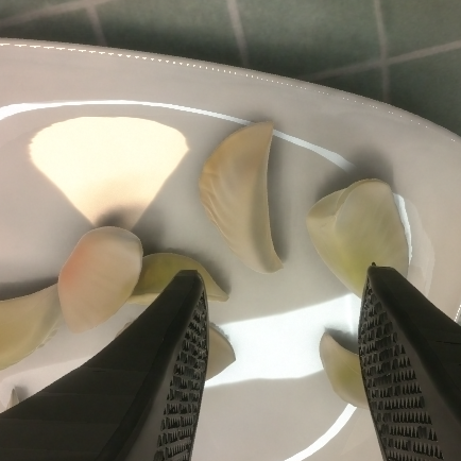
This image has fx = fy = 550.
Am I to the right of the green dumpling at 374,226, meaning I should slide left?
no

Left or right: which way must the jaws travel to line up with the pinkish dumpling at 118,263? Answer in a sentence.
In this image, the pinkish dumpling at 118,263 sits on the gripper's left.

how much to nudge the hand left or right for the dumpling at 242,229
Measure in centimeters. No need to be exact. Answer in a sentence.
The TCP must translate sideways to align with the dumpling at 242,229, by 1 centimeter left.

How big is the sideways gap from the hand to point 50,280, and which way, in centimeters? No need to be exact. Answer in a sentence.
Lining my fingers up with point 50,280 takes a sideways move of 9 centimeters left.

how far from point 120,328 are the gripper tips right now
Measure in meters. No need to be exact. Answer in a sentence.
Measured at the fingertips, my distance to point 120,328 is 0.14 meters.

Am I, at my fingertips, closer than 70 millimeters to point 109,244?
no

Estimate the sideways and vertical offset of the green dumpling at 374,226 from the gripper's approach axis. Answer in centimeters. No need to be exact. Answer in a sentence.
To line the gripper up with the green dumpling at 374,226 in its own frame, it should move 4 centimeters right and 2 centimeters down.

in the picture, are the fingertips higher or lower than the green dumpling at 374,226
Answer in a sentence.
The fingertips are lower in the picture.

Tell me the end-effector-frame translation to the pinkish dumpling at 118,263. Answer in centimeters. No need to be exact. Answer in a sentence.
Measured from the fingertips in the end effector's frame, the pinkish dumpling at 118,263 lies 6 centimeters left, 3 centimeters down and 7 centimeters forward.

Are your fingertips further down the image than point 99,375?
No.

